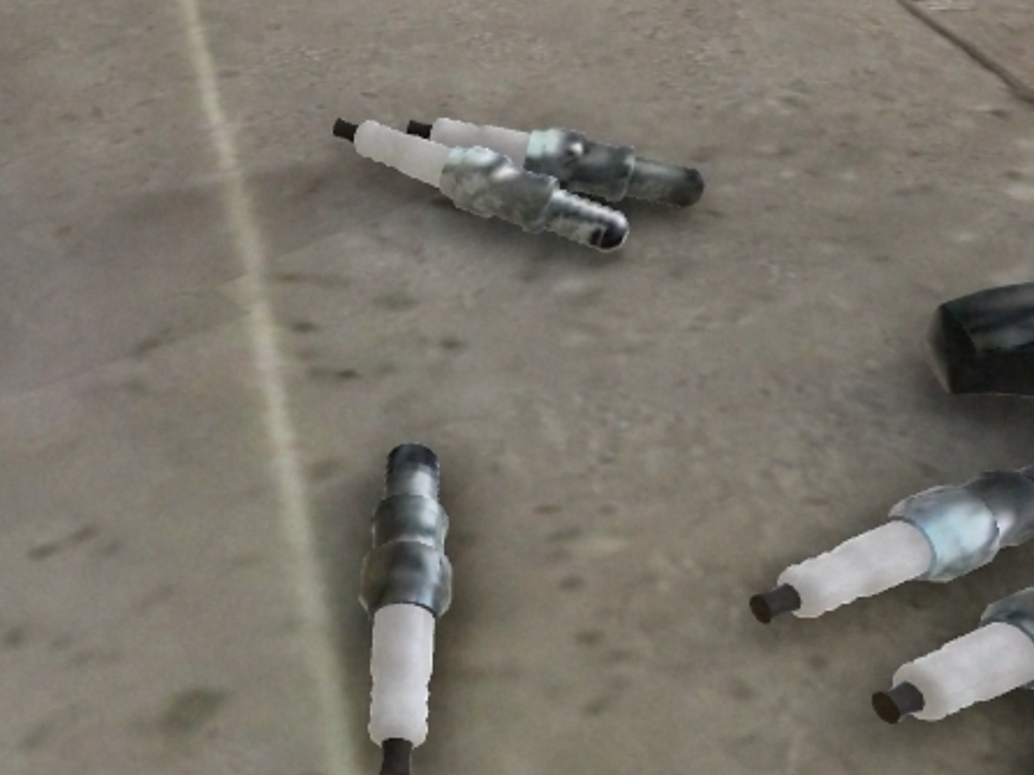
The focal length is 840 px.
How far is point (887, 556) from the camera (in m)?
0.154
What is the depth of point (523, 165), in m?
0.236
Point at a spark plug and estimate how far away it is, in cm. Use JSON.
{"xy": [410, 581], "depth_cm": 15.0}
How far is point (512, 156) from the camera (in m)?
0.237
